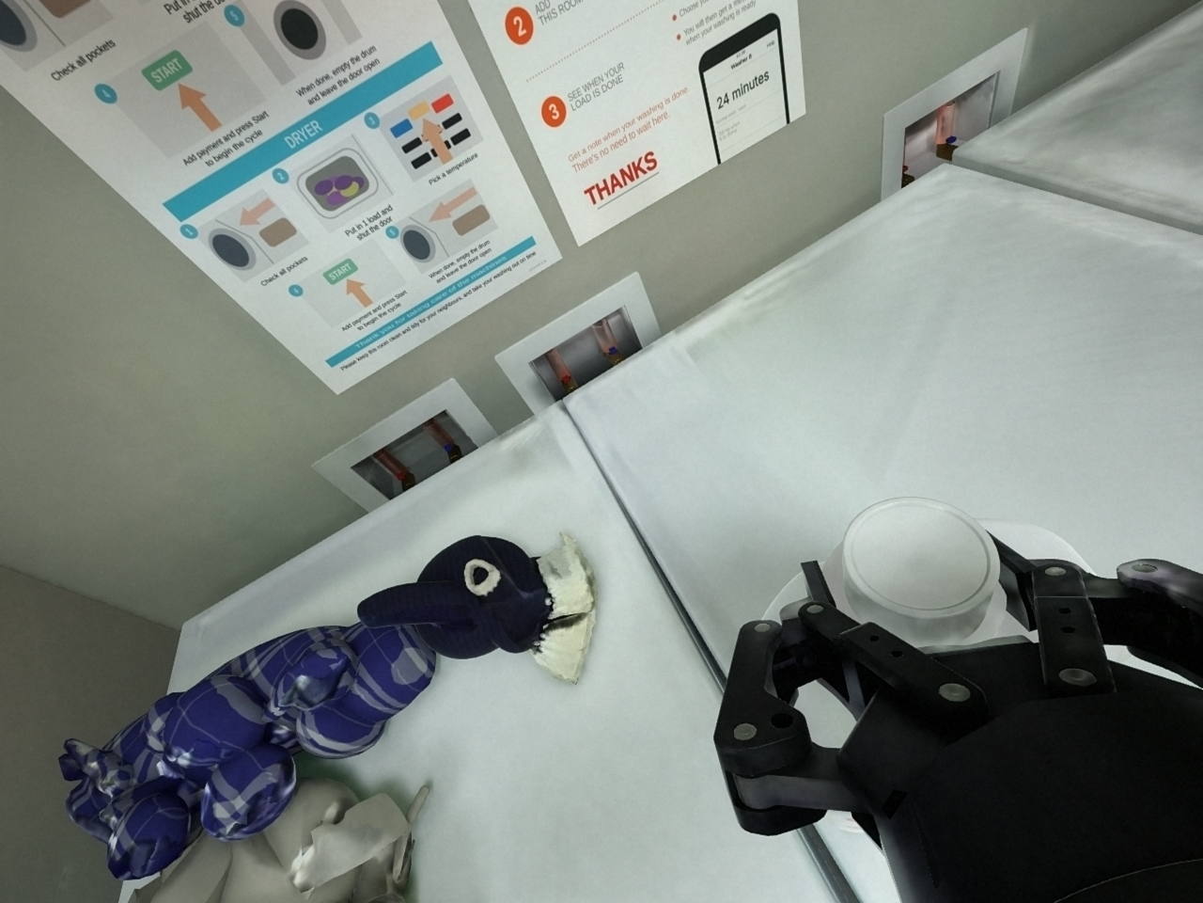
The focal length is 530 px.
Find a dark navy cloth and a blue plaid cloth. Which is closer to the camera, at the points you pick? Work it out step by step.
Dark navy cloth: pixel (495, 579), depth ≈ 50.6 cm
Blue plaid cloth: pixel (147, 811), depth ≈ 45.3 cm
Comparison: 45.3 < 50.6
Answer: blue plaid cloth
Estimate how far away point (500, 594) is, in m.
0.518
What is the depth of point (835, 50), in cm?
77.0
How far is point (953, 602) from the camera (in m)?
0.164
